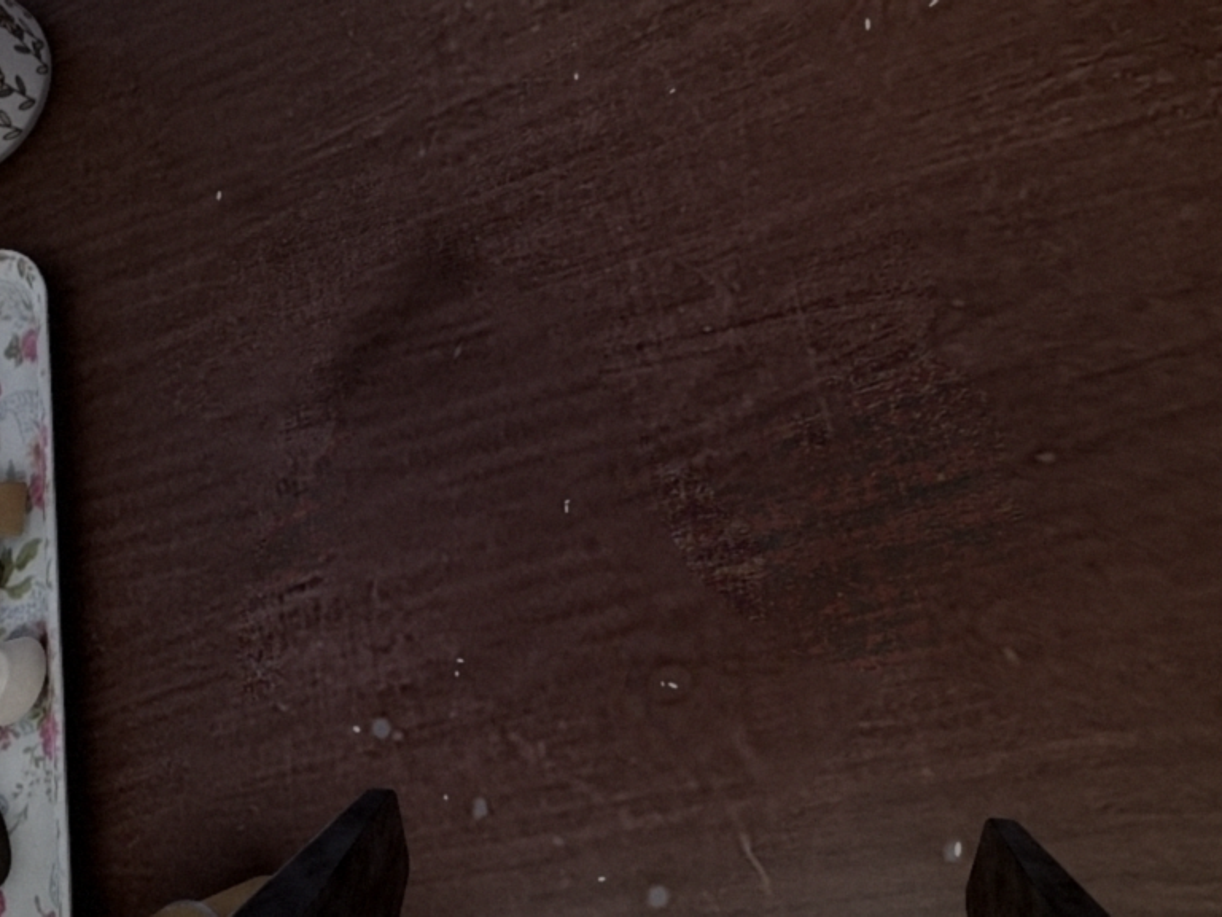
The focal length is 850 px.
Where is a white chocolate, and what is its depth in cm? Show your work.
Position in the image: (5, 669)
Edge pixels: (0, 643), (0, 725)
Span in pixels = 725 - 643 = 82 px
Real span: about 3.2 cm
Distance from the camera = focal length * real span / span in pixels = 850 * 3.2 / 82 = 33.2 cm
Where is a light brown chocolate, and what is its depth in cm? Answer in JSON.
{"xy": [2, 518], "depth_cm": 33.5}
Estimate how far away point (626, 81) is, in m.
0.314
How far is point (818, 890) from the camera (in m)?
0.252
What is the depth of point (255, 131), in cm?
35.4
